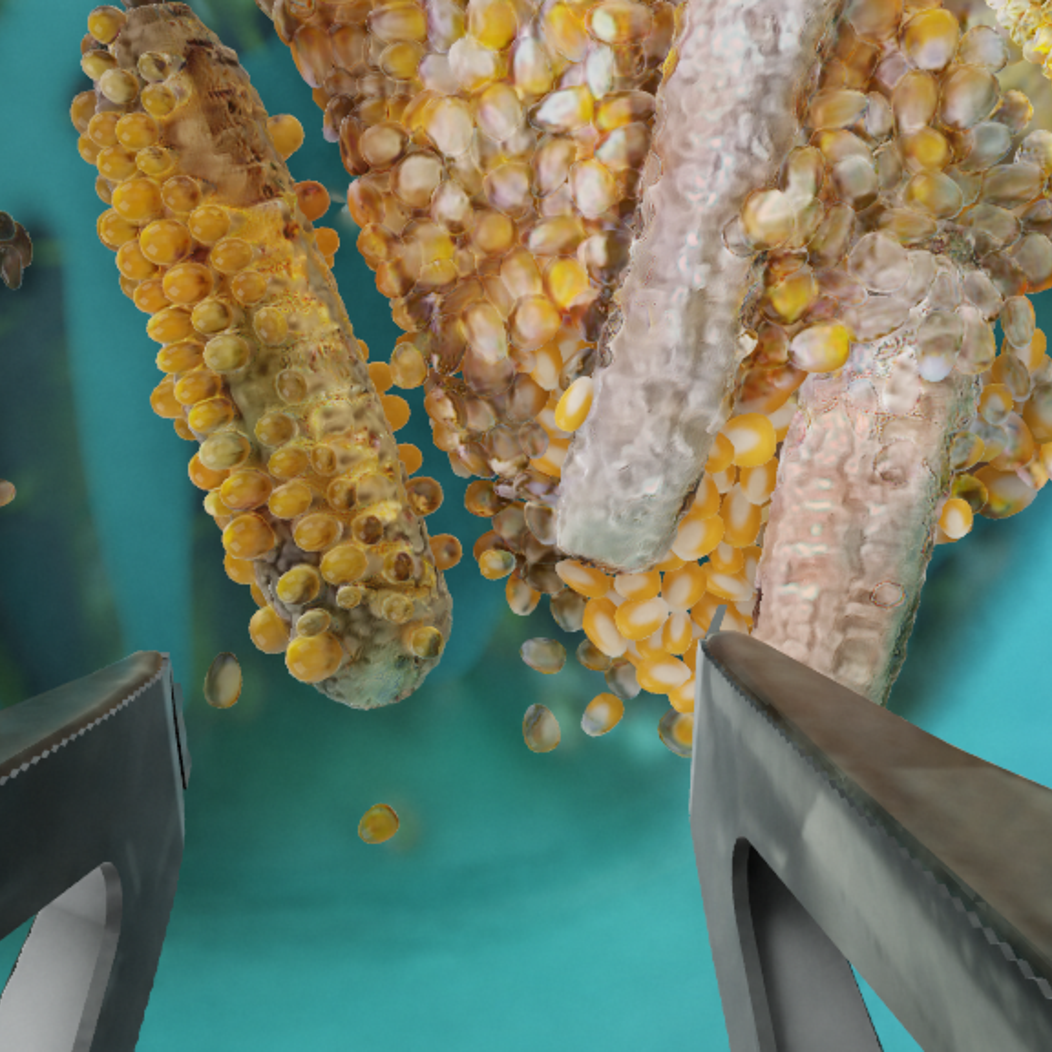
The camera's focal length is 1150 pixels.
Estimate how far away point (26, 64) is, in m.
0.237
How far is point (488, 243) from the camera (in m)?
0.220
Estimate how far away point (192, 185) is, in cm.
19.9
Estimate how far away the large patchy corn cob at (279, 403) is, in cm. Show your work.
True size ≈ 13.3 cm
Edge pixels: (129, 10), (394, 703)
Apparent size = sqrt((394 - 129)^2 + (703 - 10)^2) = 742 px
Depth = focal length * true size / apparent size = 1150 * 13.3 / 742 = 20.6 cm
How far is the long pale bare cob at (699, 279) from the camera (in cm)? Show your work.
True size ≈ 2.5 cm
Edge pixels: (630, 259), (757, 296)
Apparent size = sqrt((757 - 630)^2 + (296 - 259)^2) = 132 px
Depth = focal length * true size / apparent size = 1150 * 2.5 / 132 = 21.8 cm
